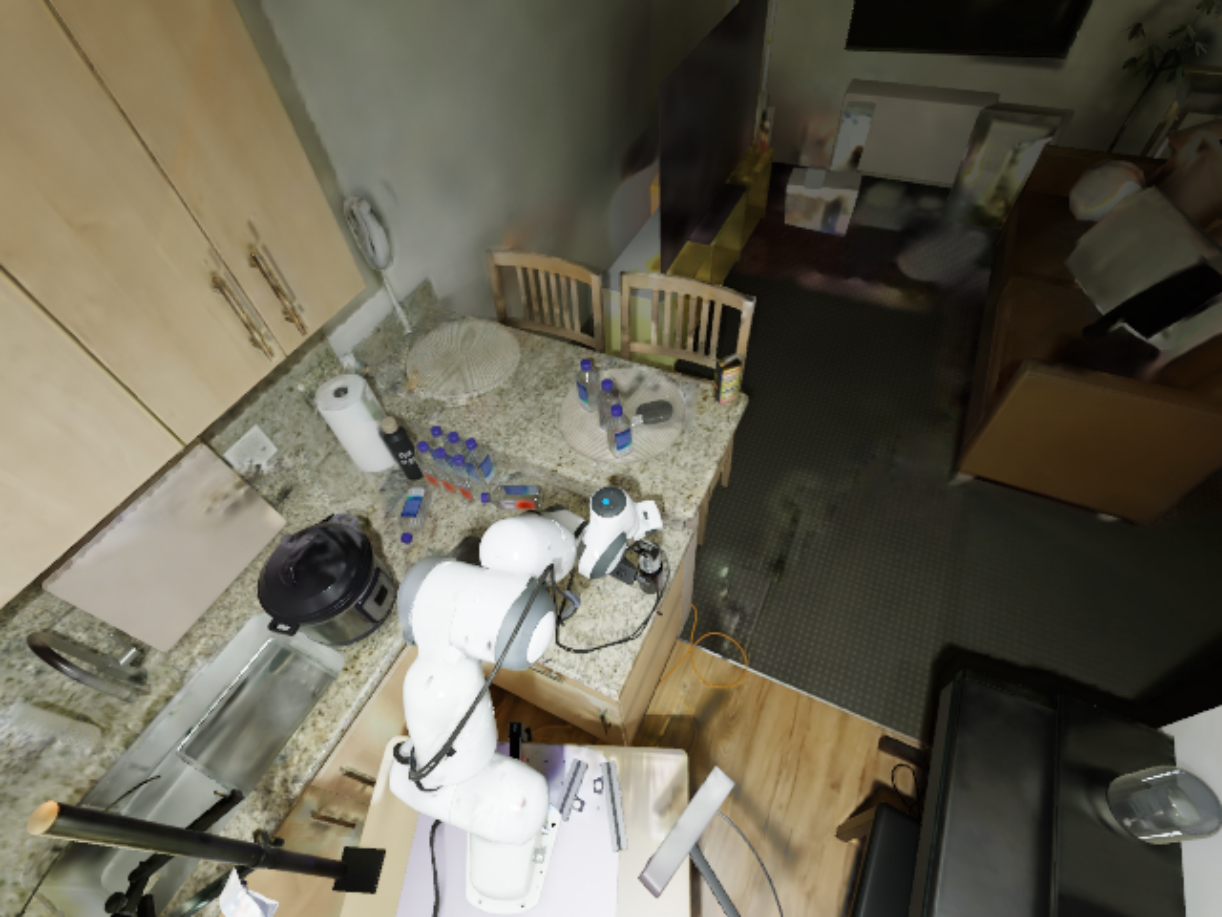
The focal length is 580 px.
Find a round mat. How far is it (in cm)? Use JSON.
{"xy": [487, 352], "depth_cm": 195.5}
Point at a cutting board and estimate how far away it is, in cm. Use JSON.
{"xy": [134, 551], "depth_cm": 138.5}
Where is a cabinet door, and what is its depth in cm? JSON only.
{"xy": [132, 287], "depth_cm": 98.1}
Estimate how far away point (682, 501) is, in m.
1.546
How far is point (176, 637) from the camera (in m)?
1.514
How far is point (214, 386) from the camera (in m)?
1.161
